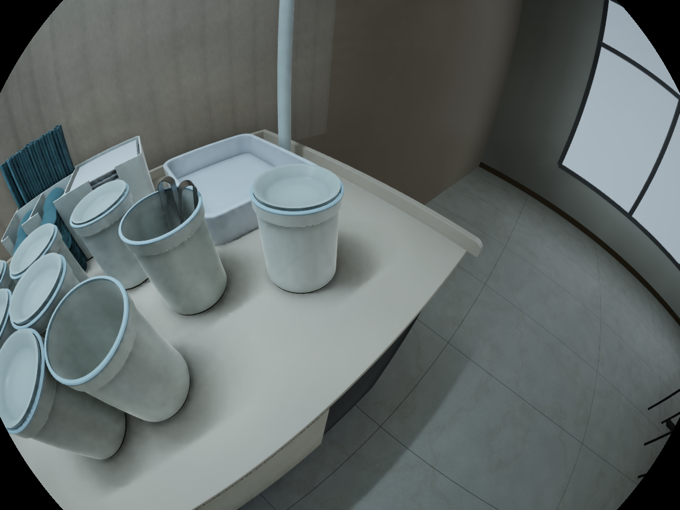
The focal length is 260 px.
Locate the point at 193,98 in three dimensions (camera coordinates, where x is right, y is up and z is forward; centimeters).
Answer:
(-38.2, 41.0, 51.6)

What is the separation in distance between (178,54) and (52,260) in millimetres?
553

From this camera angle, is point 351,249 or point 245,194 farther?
point 245,194

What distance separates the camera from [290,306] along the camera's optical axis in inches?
12.92

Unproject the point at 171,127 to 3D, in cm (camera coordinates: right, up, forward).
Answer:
(-43.8, 33.3, 52.0)

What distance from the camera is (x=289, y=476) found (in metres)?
0.784

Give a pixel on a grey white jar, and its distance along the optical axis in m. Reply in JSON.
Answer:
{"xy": [94, 351], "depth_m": 0.174}

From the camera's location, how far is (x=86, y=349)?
0.532ft

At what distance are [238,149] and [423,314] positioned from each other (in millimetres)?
1269

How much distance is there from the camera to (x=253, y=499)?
684 millimetres

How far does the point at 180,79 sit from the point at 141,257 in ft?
1.760

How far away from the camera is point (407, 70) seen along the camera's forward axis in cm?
103.6

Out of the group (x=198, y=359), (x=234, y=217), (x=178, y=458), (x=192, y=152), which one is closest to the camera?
(x=178, y=458)

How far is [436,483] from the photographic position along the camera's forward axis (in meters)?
0.767

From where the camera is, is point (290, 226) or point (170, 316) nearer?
point (290, 226)

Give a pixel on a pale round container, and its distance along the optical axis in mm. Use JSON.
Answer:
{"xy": [48, 230], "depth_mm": 201}

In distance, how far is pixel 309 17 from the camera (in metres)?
0.569

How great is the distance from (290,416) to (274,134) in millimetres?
714

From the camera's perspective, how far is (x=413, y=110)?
1.276 m
